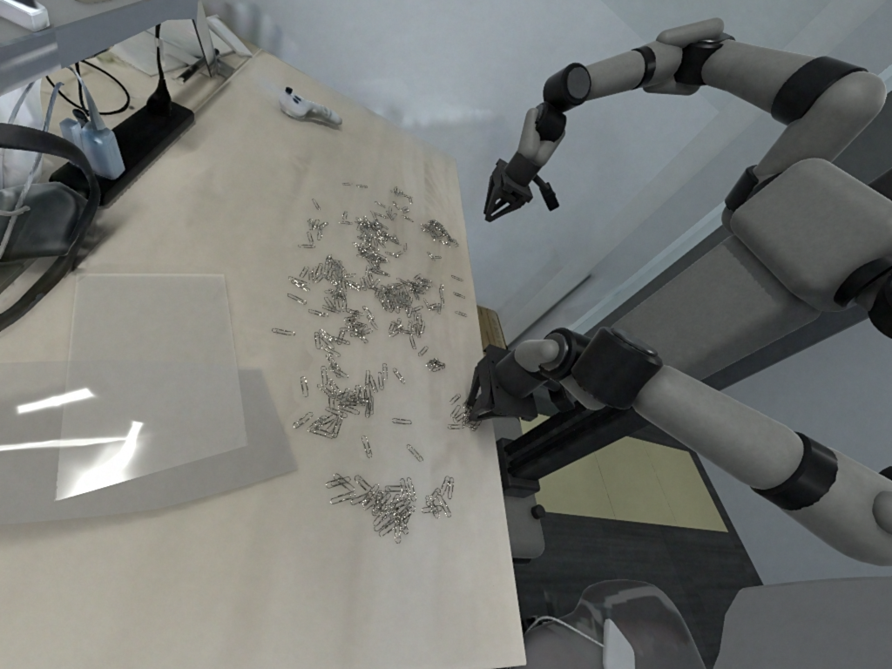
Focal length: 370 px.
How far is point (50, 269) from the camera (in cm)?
37.0
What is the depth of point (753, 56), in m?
0.60
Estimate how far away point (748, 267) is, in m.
0.58
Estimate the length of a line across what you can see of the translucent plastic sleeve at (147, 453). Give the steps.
Actual size: about 14.0 cm
Edge pixels: (144, 360), (149, 509)
Apparent size = sqrt((149 - 144)^2 + (509 - 360)^2) = 149 px
